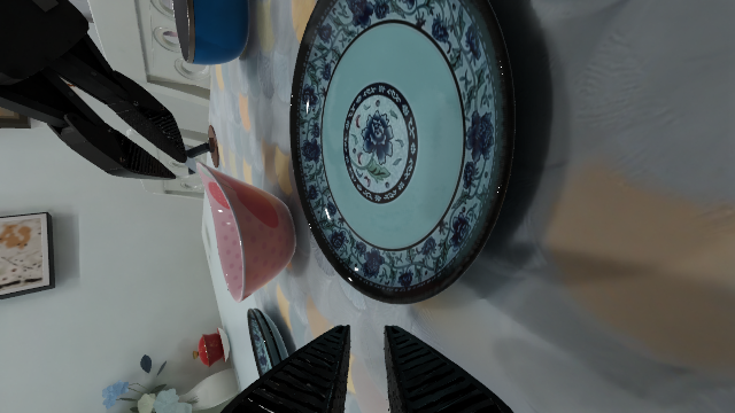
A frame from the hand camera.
shallower of the phone stand at pixel (192, 152) and the white vase at pixel (226, 389):
the phone stand
larger camera distance the pink bowl at pixel (246, 211) or the red tea cup at pixel (210, 341):
the red tea cup
measured depth of the blue floral plate at pixel (258, 336):
19 inches
